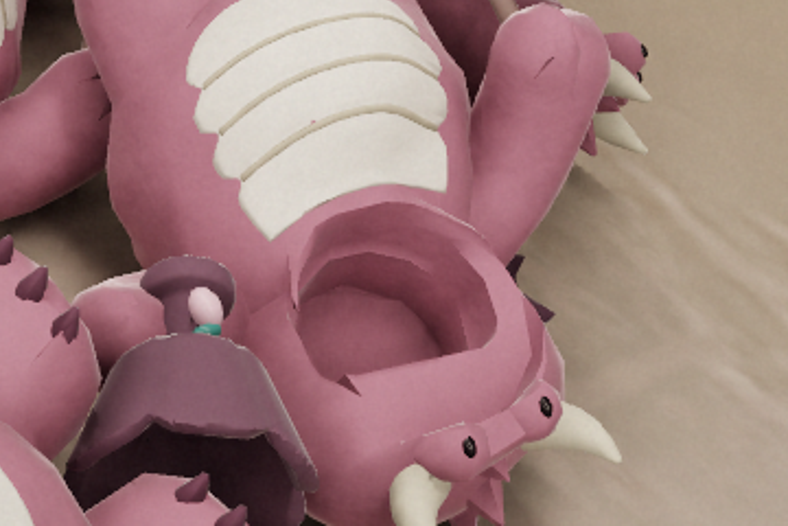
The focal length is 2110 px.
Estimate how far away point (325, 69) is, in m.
0.223
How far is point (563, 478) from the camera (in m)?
0.236
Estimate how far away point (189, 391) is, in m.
0.182
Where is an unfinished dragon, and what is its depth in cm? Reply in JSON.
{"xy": [340, 196], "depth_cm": 22.2}
